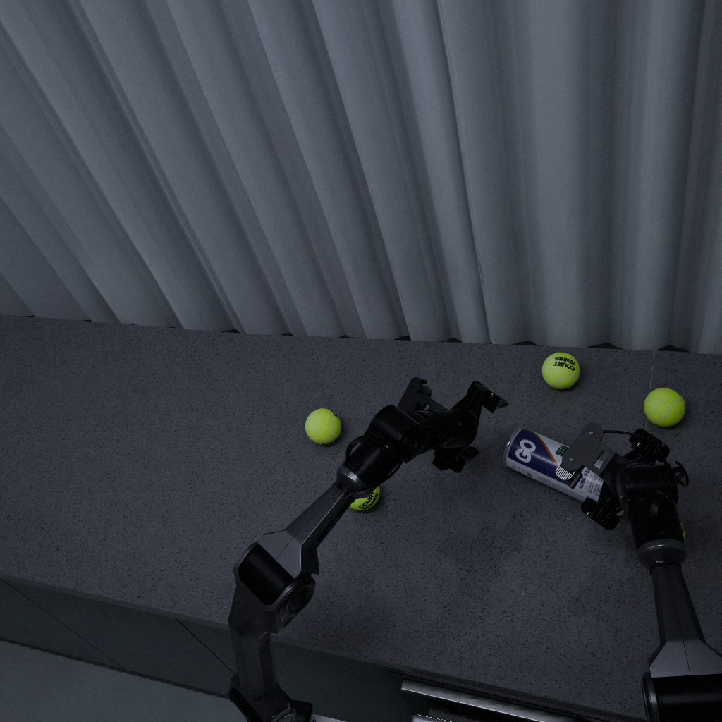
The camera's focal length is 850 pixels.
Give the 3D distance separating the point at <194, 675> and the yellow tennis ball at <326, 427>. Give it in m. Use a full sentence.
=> The Euclidean distance from the point at <194, 675> to the yellow tennis ball at <326, 427> measures 0.86 m.
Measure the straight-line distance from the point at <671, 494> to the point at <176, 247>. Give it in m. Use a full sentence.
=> The point at <176, 247> lies at a distance from the point at <671, 494> of about 1.04 m.
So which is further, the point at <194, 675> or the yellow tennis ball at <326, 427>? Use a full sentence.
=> Between the point at <194, 675> and the yellow tennis ball at <326, 427>, the greater distance from the camera belongs to the point at <194, 675>.
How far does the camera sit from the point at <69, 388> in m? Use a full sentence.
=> The distance from the camera to the point at <69, 388> comes out to 1.84 m.
